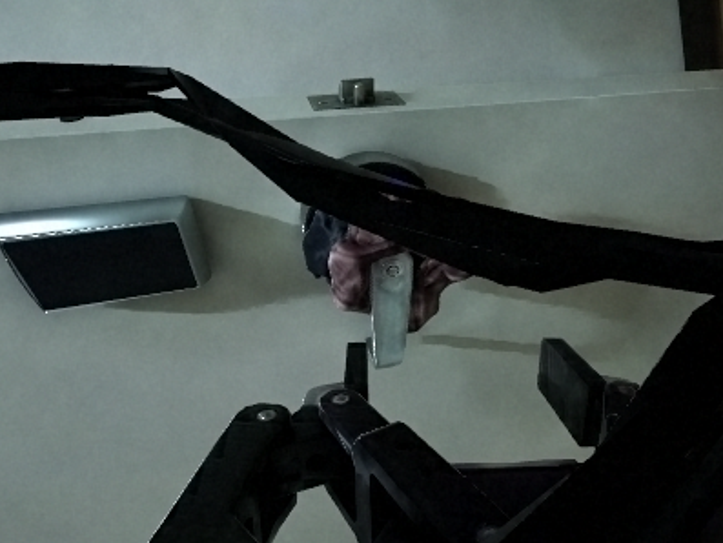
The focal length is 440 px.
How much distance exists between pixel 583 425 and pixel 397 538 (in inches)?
3.08

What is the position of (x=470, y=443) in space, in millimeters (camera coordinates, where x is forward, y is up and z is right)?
(535, -219, 140)

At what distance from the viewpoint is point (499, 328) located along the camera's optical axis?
1.354 ft

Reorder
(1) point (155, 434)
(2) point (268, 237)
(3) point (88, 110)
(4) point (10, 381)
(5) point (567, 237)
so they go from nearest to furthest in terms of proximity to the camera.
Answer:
1. (5) point (567, 237)
2. (3) point (88, 110)
3. (2) point (268, 237)
4. (4) point (10, 381)
5. (1) point (155, 434)

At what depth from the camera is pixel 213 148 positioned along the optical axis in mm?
259

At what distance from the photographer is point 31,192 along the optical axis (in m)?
0.253

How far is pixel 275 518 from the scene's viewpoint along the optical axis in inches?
4.18

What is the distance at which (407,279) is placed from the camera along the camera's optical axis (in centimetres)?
26.5

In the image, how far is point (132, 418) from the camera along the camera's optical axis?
371 millimetres

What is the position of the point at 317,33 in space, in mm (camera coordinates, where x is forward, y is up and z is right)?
(812, 420, -72)

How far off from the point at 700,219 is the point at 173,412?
1.645 ft

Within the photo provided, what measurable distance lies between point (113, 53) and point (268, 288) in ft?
2.150

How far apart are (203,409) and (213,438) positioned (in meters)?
0.045

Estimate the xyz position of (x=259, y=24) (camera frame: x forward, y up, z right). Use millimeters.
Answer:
(797, 423, -171)

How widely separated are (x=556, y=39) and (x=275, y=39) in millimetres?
555

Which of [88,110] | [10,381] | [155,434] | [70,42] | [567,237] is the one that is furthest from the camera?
[70,42]

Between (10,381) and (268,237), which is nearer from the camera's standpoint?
(268,237)

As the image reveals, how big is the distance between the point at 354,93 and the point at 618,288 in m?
0.325

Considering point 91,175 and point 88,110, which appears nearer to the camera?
point 88,110

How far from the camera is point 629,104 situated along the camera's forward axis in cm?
29.9

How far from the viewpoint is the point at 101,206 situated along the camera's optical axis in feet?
0.860

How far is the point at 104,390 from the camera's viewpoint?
347 millimetres

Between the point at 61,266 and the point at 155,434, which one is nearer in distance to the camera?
the point at 61,266
